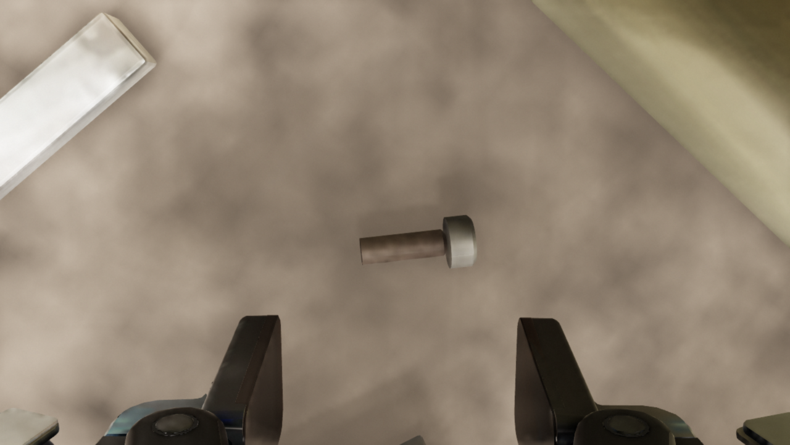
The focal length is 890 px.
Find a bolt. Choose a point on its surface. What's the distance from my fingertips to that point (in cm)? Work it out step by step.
Where the fingertips would meet: pixel (398, 365), depth ≈ 15.6 cm
Bolt: pixel (450, 243), depth ≈ 20.2 cm
Ahead = object depth − fingertip depth = 20.2 − 15.6 = 4.6 cm
Right of the fingertips ≈ 1.2 cm
Down from the fingertips ≈ -2.0 cm
Distance = √(ahead² + right² + down²) = √(4.6² + 1.2² + (-2.0)²) = 5.2 cm
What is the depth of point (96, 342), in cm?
20.8
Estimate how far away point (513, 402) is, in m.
0.222
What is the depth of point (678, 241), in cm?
22.1
